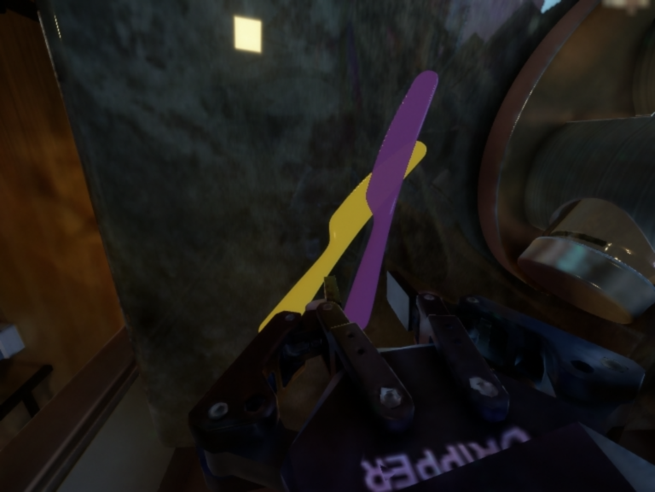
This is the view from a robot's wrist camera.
[request] How far is the yellow knife at (350, 215) from my fingertips in cm?
[reply] ~4.8 cm
